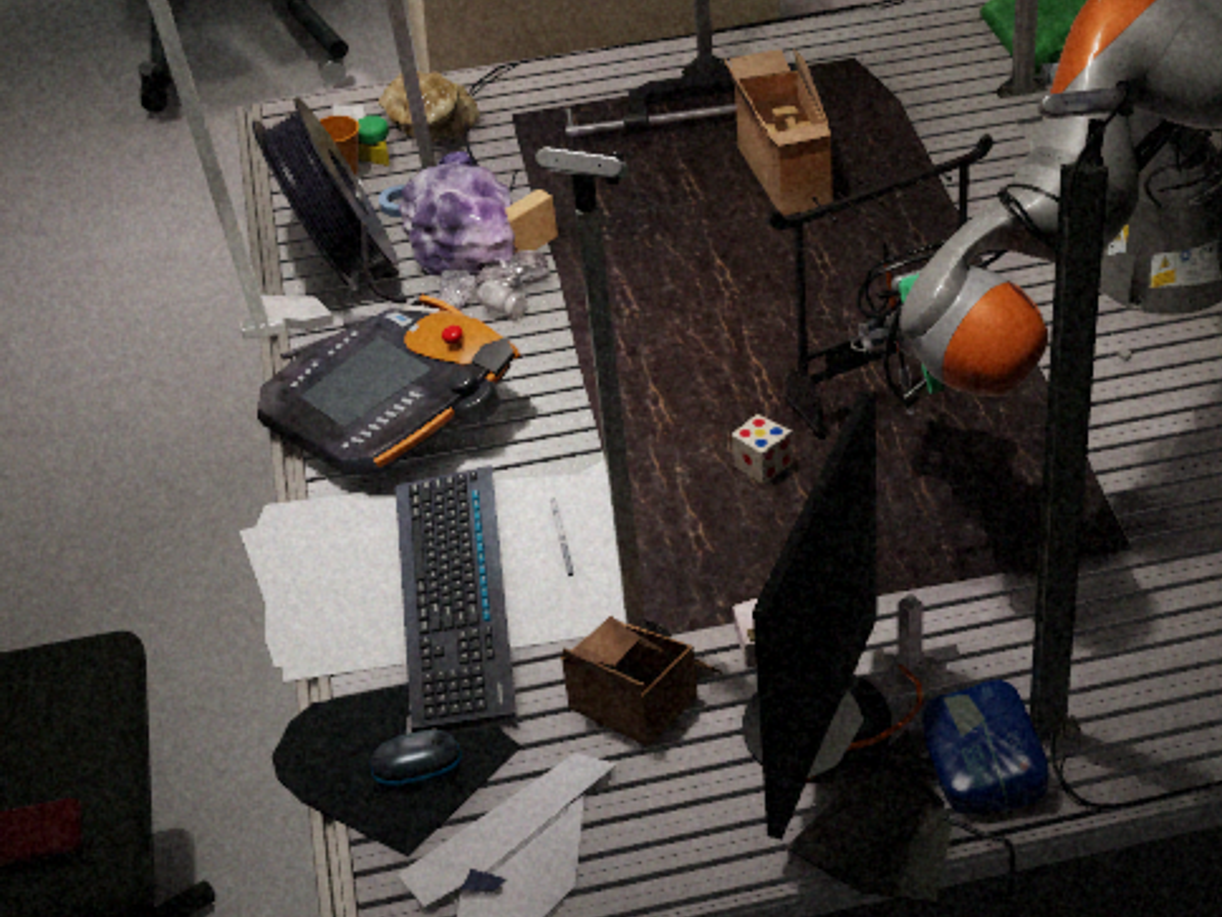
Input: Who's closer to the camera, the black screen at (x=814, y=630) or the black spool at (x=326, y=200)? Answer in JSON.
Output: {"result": "black screen"}
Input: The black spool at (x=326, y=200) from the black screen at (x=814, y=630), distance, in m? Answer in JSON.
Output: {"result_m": 1.17}
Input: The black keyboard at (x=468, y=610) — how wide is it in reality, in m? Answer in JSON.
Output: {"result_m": 0.13}
